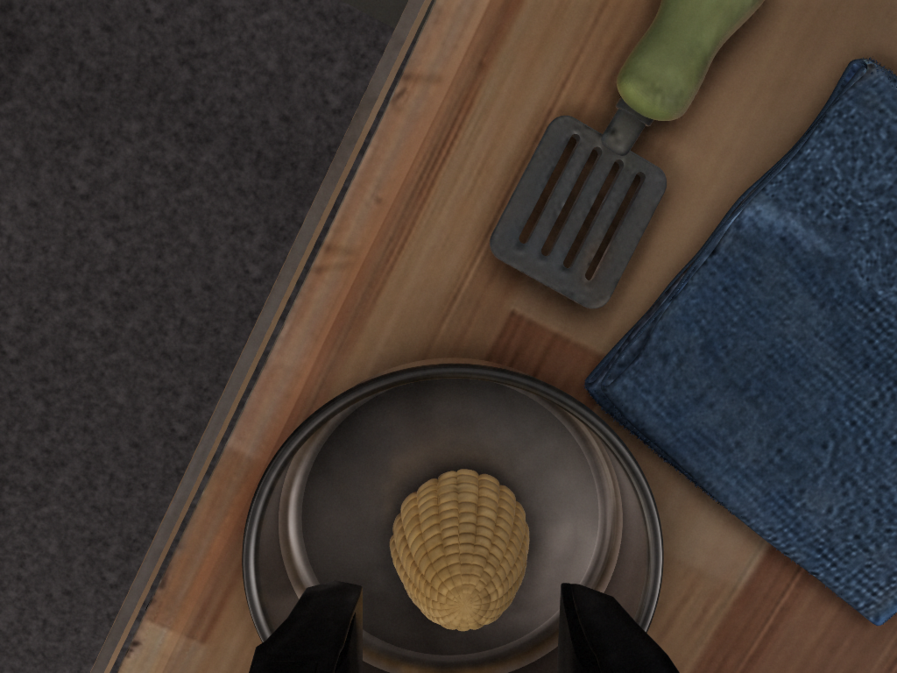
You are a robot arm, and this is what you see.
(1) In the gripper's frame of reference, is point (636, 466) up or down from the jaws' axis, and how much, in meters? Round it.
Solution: up 0.03 meters
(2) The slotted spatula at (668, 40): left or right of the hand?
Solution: right
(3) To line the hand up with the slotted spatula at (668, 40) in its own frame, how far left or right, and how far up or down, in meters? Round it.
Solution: right 0.05 meters, up 0.12 meters
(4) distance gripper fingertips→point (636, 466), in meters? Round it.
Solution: 0.05 meters
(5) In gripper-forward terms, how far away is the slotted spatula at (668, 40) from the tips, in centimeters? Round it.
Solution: 3 centimeters
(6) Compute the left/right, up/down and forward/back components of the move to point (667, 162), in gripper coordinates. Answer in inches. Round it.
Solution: right 2 inches, up 4 inches, forward 2 inches
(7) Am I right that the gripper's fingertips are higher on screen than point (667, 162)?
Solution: no
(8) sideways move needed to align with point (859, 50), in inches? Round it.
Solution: right 4 inches
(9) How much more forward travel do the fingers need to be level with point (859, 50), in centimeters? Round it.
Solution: 5 centimeters
